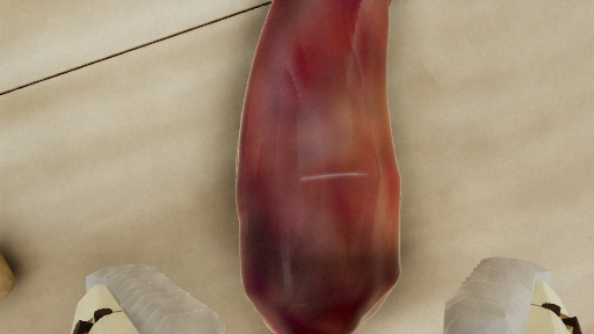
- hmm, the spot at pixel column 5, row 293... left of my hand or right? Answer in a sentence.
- In the photo, the spot at pixel column 5, row 293 is found to the left of the gripper.
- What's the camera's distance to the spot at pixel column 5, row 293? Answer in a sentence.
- The scene depth at the spot at pixel column 5, row 293 is 0.158 metres.
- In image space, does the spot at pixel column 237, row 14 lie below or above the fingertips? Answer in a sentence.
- In the photo, the spot at pixel column 237, row 14 is above the fingertips.
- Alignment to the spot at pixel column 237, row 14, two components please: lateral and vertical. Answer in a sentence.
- Aligning the claw with the spot at pixel column 237, row 14 in the end effector's frame takes 0.024 metres left and 0.078 metres up.
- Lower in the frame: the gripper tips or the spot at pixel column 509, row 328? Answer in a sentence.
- The spot at pixel column 509, row 328 is lower in the frame.
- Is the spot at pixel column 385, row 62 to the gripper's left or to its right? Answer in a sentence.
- To reach the spot at pixel column 385, row 62, the hand has to go right.
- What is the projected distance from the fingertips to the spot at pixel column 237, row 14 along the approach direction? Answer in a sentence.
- The along-axis distance from the fingertips to the spot at pixel column 237, row 14 works out to 0.025 metres.
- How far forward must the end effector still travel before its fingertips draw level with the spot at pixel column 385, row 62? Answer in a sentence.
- Along the gripper's pointing direction, the spot at pixel column 385, row 62 lies ahead of the fingertips by 0.008 metres.
